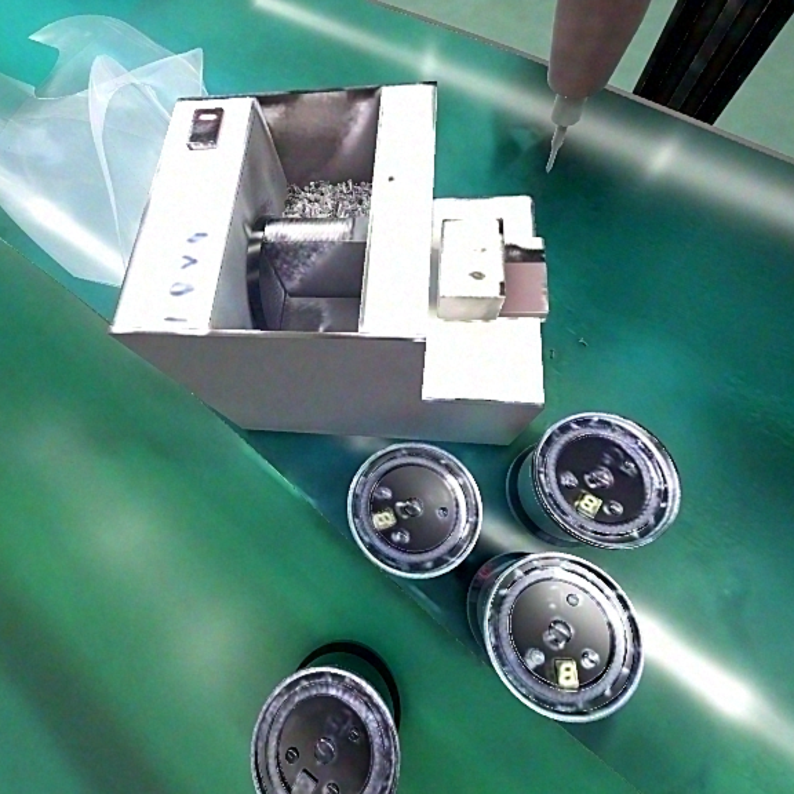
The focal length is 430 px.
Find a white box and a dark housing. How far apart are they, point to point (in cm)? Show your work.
White box: at (447, 354), depth: about 24.1 cm
Dark housing: at (411, 521), depth: about 23.3 cm
Offset across the image: about 9.3 cm
Depth offset = 24.1 - 23.3 = 0.8 cm
Total distance = sqrt(offset across the image^2 + depth offset^2) = sqrt(9.3^2 + 0.8^2) = 9.3 cm
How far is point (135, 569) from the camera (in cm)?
31.6
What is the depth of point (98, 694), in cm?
29.3
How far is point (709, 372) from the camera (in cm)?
30.4
